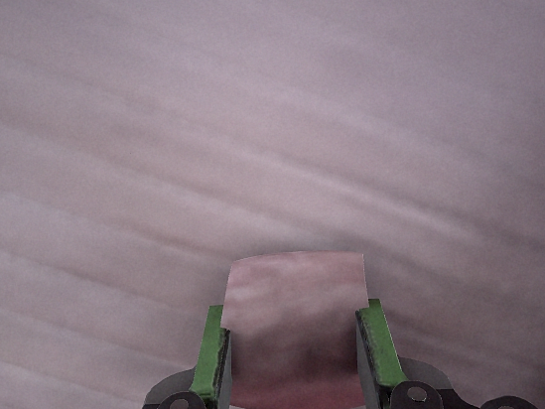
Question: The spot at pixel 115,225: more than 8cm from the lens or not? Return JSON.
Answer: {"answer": true}

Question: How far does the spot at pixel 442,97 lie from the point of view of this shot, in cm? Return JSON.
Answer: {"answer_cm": 15.2}

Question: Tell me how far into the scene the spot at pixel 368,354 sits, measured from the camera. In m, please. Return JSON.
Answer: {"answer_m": 0.123}

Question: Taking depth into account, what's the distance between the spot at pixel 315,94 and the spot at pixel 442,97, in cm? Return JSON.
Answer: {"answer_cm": 4.3}

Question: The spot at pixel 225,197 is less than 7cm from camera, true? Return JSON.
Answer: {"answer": false}

